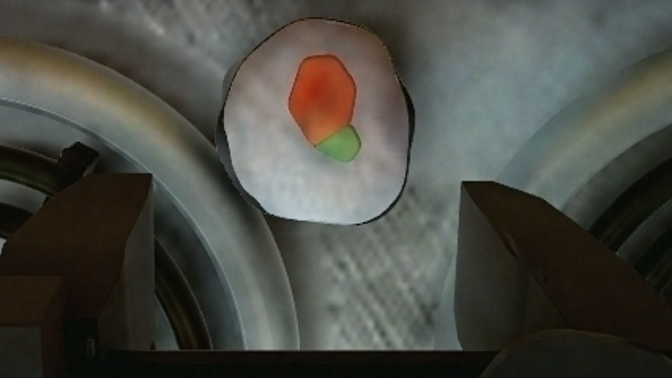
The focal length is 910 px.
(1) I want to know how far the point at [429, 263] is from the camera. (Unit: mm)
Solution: About 193 mm.
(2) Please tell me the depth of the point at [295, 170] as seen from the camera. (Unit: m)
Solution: About 0.160 m.
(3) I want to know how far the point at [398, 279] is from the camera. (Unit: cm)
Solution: About 19.3 cm.
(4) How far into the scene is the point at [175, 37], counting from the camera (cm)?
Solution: About 18.1 cm.
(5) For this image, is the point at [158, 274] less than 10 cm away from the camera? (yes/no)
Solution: No.
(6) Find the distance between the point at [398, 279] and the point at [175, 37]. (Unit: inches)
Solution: About 2.7 in.
